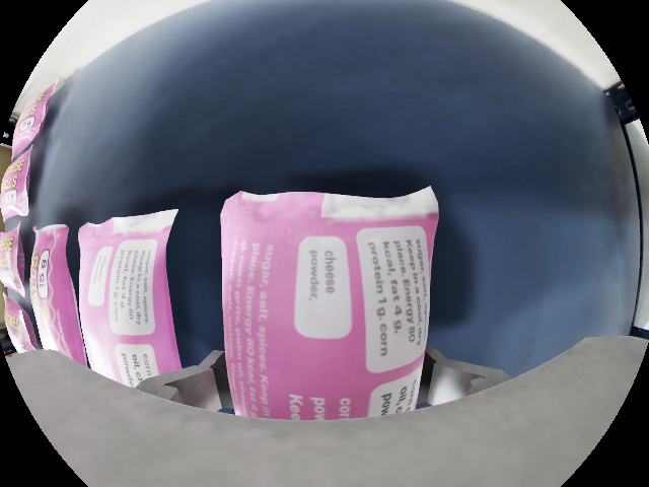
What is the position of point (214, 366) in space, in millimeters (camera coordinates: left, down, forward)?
(38, 43, 67)

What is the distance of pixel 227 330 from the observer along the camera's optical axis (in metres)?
0.062

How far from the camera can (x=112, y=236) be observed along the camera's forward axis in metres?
0.078

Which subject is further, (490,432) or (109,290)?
(109,290)

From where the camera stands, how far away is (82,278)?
0.222 feet

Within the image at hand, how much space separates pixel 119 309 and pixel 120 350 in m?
0.017

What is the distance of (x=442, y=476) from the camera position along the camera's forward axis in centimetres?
1.8

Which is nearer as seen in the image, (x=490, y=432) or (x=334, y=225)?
(x=490, y=432)

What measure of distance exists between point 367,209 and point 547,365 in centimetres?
7.2

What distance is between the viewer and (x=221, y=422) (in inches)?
1.24

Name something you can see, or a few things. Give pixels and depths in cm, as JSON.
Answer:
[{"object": "pink packet", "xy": [305, 268], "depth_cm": 6.0}]

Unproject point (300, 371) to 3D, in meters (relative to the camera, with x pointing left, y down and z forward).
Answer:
(0.006, 0.031, 0.051)

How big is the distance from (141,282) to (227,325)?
1.79 inches

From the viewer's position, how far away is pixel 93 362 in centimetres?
6.0

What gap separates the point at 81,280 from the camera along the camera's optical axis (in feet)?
0.222

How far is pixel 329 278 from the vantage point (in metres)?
0.057

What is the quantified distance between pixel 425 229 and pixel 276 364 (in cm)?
5.7
